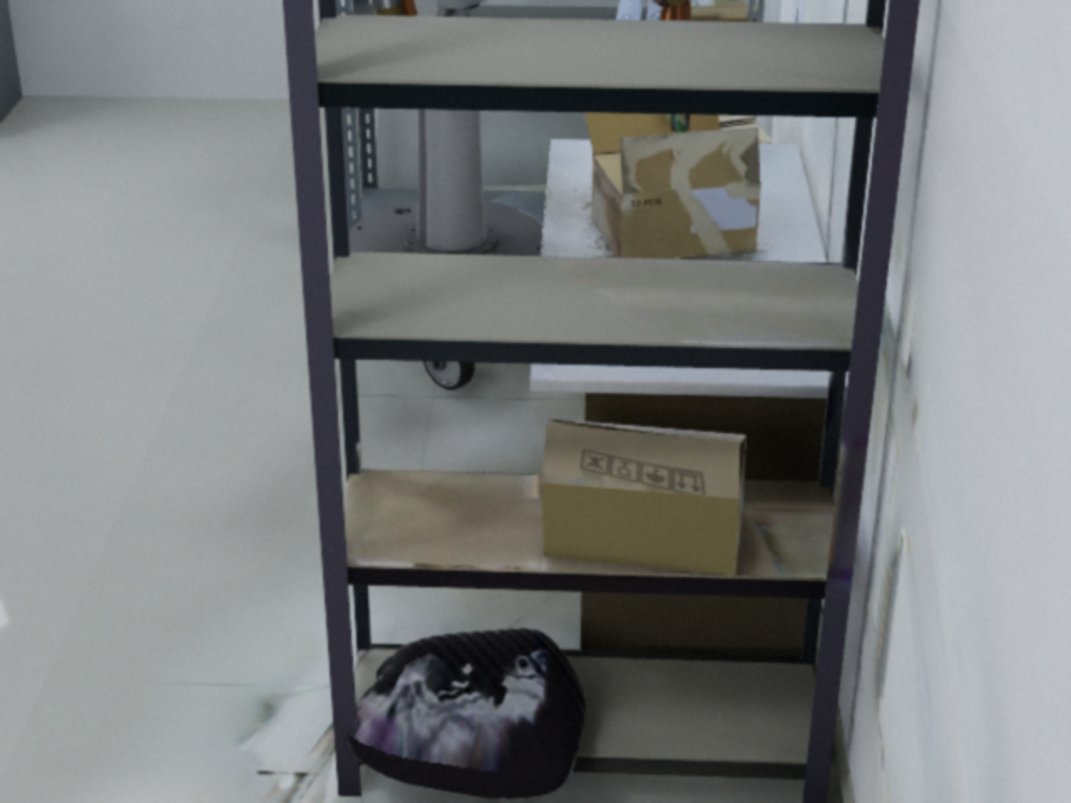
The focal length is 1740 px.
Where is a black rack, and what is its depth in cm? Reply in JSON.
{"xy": [785, 705], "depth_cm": 333.2}
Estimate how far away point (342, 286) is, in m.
2.942
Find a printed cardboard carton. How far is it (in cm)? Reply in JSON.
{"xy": [586, 506], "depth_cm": 297.2}
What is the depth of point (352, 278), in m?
2.970
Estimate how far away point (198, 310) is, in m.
5.023
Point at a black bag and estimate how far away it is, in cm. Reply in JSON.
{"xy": [529, 718], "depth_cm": 316.2}
